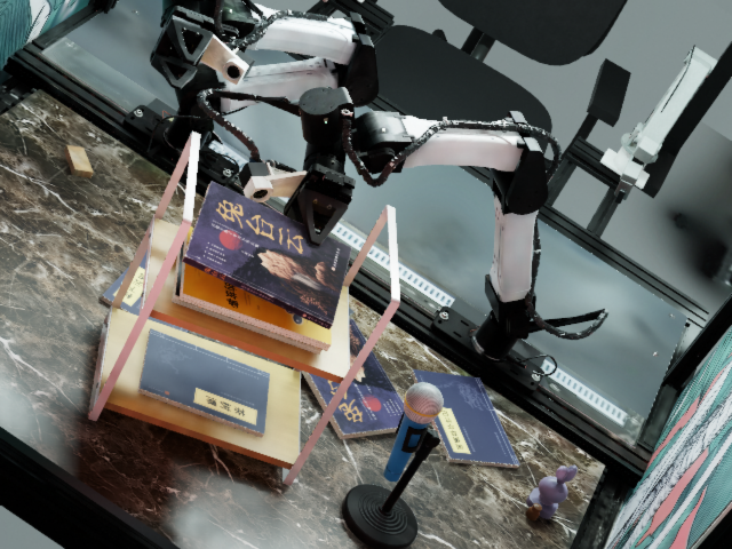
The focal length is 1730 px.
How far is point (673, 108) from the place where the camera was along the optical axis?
325.5 centimetres

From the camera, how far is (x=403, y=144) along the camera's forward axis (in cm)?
240.0

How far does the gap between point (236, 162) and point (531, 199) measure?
0.547m

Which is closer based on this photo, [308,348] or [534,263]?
[308,348]

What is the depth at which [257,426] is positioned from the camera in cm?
236.8

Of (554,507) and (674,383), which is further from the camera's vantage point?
(674,383)

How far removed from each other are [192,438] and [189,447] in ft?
0.066

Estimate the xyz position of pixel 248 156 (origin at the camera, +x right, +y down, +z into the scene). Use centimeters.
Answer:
(-20.0, -20.2, 293.8)

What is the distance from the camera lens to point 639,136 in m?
3.268

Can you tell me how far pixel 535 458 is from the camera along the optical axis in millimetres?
2681

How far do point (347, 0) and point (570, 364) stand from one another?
98.1 centimetres

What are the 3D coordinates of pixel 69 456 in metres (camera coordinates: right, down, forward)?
(-0.383, 0.235, 2.226)

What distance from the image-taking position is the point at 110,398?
2.288 meters

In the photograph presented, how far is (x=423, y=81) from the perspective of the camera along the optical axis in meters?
4.059

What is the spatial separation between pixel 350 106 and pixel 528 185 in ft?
1.056

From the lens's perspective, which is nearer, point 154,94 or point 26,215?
point 26,215

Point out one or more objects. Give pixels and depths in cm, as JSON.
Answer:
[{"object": "black microphone stand", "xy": [394, 530], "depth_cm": 237.6}, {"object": "blue book", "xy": [191, 388], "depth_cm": 236.4}, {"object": "wooden shelf", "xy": [125, 356], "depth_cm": 222.3}, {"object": "blue microphone", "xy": [431, 399], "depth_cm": 223.0}, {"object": "small purple toy", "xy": [543, 493], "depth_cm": 256.4}]

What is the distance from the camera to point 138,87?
2941 millimetres
